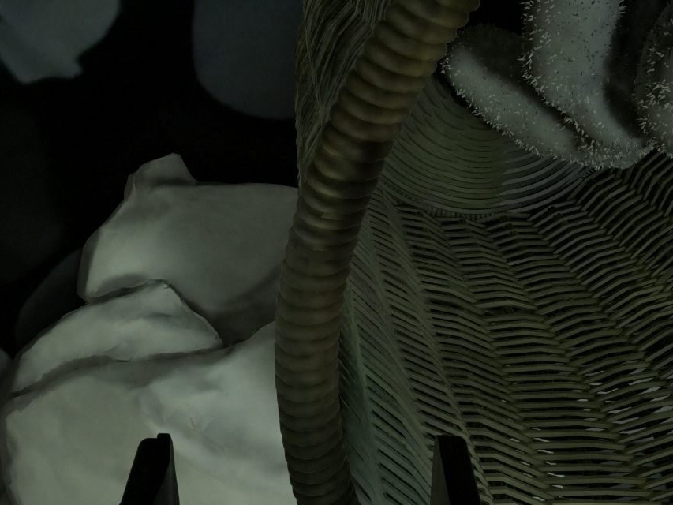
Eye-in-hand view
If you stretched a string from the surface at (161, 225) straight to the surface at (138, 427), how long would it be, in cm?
10.1

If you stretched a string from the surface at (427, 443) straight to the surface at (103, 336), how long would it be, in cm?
19.9

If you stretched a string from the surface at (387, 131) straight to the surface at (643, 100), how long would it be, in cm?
19.9

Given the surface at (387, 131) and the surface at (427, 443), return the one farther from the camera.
surface at (427, 443)

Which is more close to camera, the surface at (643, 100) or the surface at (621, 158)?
surface at (643, 100)

